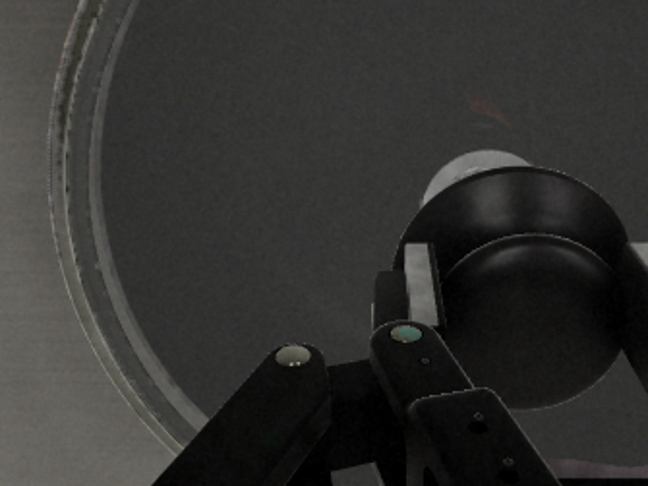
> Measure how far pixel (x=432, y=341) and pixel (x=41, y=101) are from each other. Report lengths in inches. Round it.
Close to 10 inches.
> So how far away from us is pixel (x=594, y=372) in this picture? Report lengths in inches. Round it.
Pixel (x=594, y=372) sits about 6 inches away.
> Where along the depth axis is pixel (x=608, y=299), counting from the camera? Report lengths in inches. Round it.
The camera is 6 inches from pixel (x=608, y=299).
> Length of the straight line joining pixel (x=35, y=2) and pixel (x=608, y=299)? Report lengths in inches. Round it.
The distance is about 10 inches.
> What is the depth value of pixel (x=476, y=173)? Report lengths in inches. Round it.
The camera is 7 inches from pixel (x=476, y=173).
